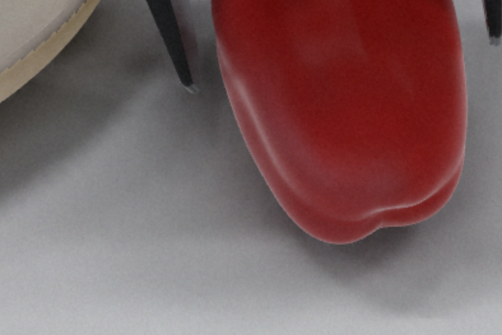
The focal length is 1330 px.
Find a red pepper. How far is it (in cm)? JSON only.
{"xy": [300, 78], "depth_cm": 29.8}
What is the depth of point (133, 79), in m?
0.368
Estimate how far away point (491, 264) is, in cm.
31.4
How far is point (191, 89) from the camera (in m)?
0.339
